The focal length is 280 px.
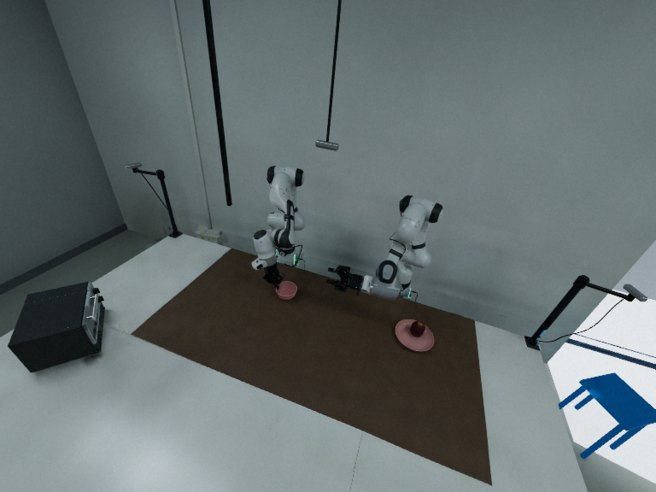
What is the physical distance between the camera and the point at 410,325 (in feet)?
5.006

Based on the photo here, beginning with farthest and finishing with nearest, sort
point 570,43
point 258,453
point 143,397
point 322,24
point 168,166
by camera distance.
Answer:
1. point 168,166
2. point 322,24
3. point 570,43
4. point 143,397
5. point 258,453

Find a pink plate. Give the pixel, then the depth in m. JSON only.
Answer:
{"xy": [409, 342], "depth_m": 1.437}

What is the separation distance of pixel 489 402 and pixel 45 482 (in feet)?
5.298

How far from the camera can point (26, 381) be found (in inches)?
44.08

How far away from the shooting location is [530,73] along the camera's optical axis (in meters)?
1.449

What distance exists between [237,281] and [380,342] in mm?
893

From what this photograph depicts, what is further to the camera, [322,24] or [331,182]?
[331,182]

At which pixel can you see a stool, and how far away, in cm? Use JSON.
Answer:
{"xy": [600, 392], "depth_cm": 167.6}

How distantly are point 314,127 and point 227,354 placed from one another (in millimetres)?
1522

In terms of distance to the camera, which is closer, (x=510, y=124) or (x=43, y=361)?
(x=43, y=361)

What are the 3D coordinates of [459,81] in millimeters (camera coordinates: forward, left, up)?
(1564, -723, 907)

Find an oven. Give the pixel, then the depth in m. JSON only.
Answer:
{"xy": [75, 316], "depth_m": 1.165}

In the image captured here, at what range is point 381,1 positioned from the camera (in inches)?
59.10

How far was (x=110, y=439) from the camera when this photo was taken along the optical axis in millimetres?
988

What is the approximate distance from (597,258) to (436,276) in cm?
96.5

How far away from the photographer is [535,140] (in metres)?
1.583

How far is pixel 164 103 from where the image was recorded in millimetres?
2274

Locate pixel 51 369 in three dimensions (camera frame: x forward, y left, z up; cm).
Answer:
(116.7, 113.8, -50.8)

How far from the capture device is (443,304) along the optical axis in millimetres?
2356
